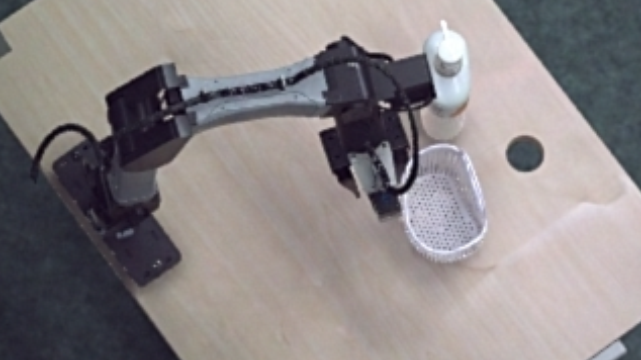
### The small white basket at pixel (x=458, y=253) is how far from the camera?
457 cm

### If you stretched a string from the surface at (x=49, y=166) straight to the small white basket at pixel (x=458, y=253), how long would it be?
54 cm

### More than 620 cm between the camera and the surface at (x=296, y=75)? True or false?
False

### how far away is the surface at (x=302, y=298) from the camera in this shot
461 cm

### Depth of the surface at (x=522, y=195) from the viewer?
465 cm

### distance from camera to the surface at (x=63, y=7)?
470 cm

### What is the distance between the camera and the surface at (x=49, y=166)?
465 cm

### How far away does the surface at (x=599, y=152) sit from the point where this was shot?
467 cm

